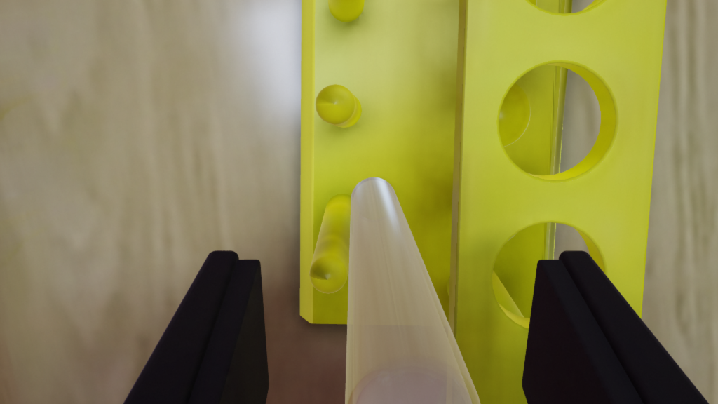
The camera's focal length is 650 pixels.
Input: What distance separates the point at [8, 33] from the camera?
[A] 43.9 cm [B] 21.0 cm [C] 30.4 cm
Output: B
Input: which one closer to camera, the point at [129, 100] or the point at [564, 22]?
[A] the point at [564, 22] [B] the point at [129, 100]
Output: A
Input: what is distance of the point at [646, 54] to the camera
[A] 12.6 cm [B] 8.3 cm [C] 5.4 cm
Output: A
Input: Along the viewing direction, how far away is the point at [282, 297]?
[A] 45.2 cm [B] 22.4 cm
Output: B
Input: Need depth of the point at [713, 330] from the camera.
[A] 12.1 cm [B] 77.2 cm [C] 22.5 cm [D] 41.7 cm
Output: C
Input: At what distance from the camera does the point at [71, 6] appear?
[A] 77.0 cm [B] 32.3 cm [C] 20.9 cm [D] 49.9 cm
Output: C
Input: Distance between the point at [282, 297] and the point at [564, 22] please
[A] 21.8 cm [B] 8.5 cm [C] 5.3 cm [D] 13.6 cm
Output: D
